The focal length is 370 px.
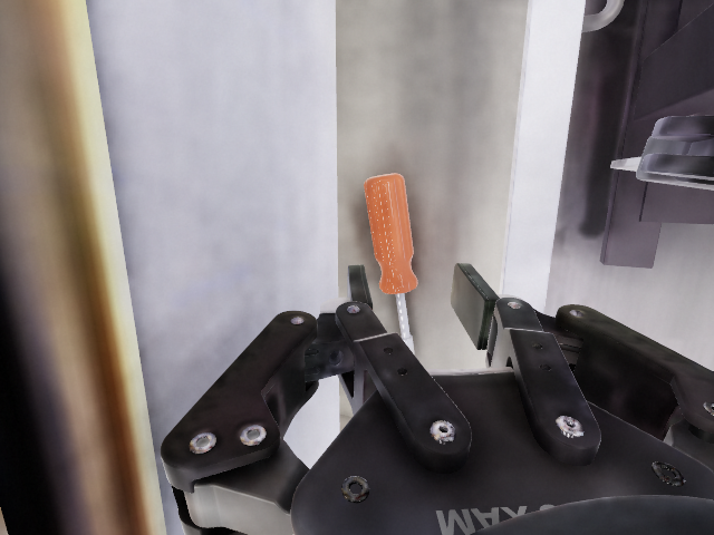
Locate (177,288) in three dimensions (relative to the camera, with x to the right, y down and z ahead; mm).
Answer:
(-48, 6, 100)

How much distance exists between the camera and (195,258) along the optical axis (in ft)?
0.345

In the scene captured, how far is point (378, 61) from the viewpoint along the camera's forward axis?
27.0 centimetres

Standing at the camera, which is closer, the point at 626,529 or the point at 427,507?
the point at 626,529

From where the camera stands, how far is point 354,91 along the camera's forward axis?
28.1 cm

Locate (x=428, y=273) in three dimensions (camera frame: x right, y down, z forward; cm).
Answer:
(5.6, 0.5, 29.2)

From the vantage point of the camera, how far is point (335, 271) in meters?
0.198

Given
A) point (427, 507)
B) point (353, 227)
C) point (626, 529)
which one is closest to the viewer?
point (626, 529)

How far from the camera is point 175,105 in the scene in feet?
0.310

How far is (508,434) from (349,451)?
0.113 feet

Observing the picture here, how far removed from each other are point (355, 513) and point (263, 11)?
0.472ft

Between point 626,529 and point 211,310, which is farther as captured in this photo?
point 211,310

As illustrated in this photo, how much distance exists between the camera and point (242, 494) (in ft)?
0.235

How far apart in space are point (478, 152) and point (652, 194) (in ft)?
1.642

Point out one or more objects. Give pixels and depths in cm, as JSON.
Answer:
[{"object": "orange screwdriver", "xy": [386, 219], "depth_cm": 25.9}]

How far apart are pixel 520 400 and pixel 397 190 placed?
188 millimetres

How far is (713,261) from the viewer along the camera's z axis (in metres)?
0.673

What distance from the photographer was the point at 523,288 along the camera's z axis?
0.550 ft
